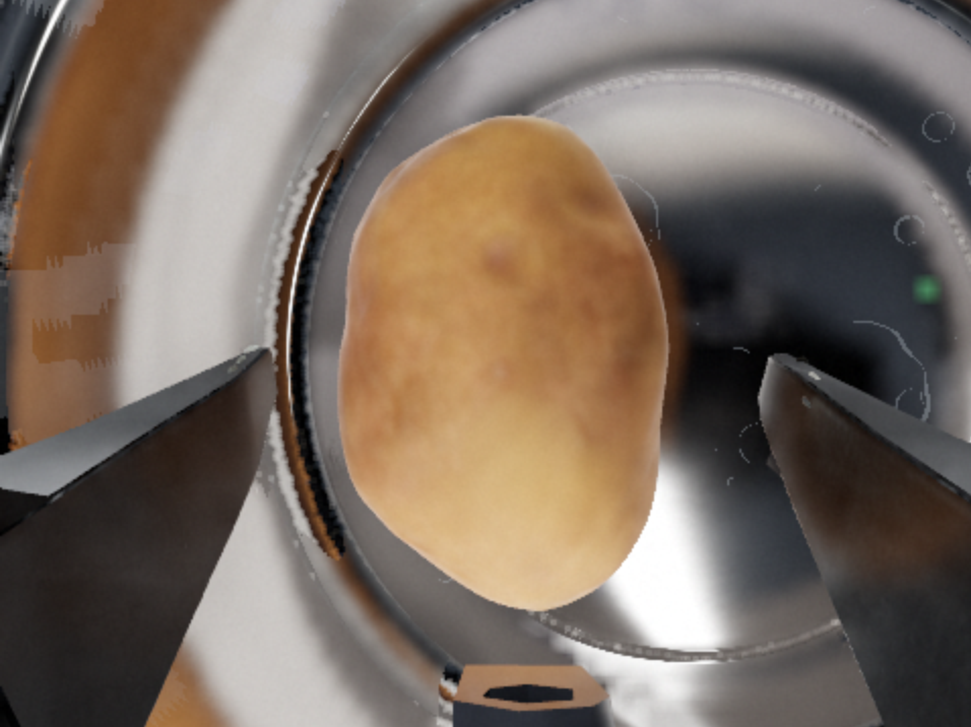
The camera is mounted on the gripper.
Q: how much further forward from fingertips to pixel (x=328, y=133)
Give it in millimetres. Return JSON.
A: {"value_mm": 61}
Q: Is the robot's tool lined up with pixel (x=328, y=133), allowing 20 mm of error? Return JSON.
A: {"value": false}
Q: Pixel (x=315, y=271), left of the hand or right of it? Return JSON.
A: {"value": "left"}
Q: Are the gripper and pixel (x=486, y=616) aligned to within 50 mm? Return JSON.
A: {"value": false}
Q: How far ahead of the fingertips, along the gripper's axis, is pixel (x=315, y=271) in millimetres? Return JSON.
A: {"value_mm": 56}
Q: Tell me the distance from the viewpoint to pixel (x=486, y=616). Give it in millimetres. Return JSON.
A: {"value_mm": 186}
